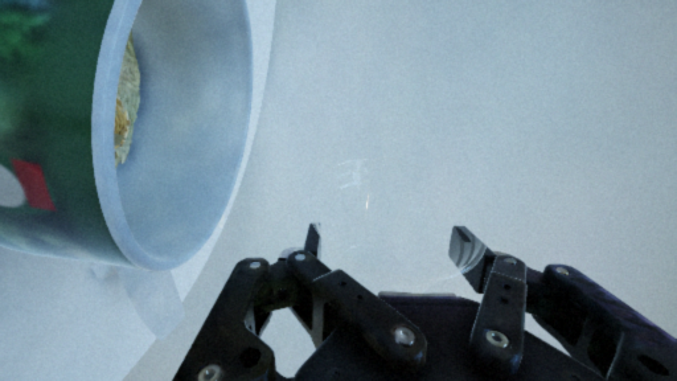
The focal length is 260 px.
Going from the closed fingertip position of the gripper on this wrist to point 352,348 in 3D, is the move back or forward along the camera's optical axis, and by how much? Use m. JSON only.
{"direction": "back", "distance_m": 0.097}

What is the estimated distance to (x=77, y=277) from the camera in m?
0.167

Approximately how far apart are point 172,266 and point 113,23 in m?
0.077

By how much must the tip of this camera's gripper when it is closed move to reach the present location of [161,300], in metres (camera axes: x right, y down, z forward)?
(-0.162, 0.056, 0.021)

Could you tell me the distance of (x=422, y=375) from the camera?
0.218 feet

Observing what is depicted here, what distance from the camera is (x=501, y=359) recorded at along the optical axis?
64 mm

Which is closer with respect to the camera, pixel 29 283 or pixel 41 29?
pixel 41 29

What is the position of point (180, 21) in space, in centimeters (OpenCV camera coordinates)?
(-7.8, -8.4, 12.7)

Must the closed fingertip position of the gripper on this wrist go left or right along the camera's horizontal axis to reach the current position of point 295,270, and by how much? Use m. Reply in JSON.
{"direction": "left", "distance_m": 0.047}

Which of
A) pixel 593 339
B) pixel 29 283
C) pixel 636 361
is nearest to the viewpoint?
pixel 636 361

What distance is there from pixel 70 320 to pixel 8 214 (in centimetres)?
17.1

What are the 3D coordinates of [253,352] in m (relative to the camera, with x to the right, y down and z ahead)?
(-0.024, 0.045, 0.071)

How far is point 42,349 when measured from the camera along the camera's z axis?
0.153m

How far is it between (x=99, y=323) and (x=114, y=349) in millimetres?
46

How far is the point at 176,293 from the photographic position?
202 millimetres

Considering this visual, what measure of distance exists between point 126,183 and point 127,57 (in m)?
0.065

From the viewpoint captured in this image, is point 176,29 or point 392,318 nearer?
point 392,318

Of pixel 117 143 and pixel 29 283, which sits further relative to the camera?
pixel 29 283

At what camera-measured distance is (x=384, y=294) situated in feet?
0.316

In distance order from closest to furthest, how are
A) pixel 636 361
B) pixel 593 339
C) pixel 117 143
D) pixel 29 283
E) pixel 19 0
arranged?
1. pixel 19 0
2. pixel 636 361
3. pixel 593 339
4. pixel 117 143
5. pixel 29 283

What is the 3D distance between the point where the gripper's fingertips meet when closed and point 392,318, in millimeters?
97

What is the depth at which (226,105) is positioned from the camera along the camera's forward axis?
0.156 metres

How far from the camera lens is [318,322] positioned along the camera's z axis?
9.6 centimetres

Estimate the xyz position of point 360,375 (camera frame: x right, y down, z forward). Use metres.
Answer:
(0.006, 0.048, 0.066)

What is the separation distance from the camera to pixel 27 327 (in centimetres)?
14.0

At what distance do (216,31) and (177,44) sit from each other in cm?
2.6

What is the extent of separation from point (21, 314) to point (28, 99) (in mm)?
163
